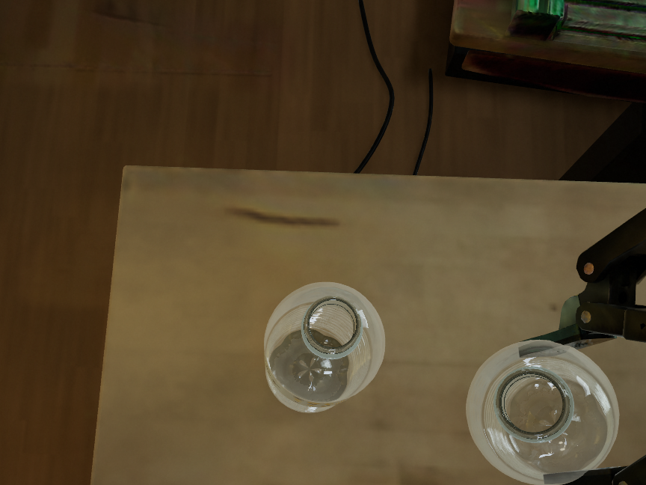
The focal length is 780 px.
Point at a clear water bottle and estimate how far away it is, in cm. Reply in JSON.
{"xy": [549, 422], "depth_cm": 45.9}
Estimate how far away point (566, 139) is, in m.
1.527
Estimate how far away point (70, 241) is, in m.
1.508
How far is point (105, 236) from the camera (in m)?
1.509
